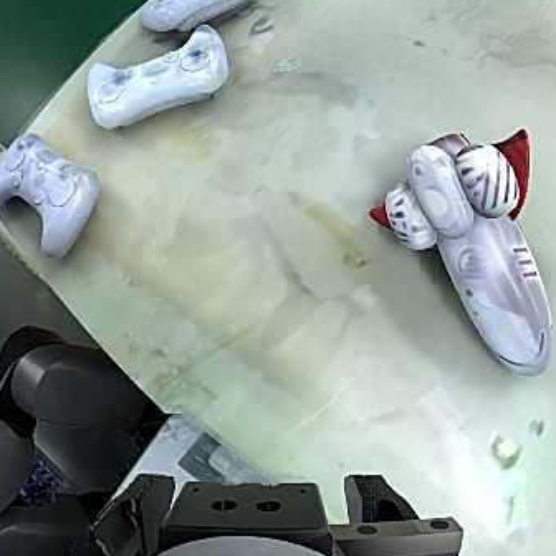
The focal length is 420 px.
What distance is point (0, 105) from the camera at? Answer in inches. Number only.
14.7
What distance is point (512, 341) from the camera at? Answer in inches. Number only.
9.1
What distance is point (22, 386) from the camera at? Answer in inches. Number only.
15.1
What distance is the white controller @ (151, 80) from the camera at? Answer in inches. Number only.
11.1
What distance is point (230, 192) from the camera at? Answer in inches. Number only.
11.6
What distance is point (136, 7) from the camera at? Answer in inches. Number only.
14.7
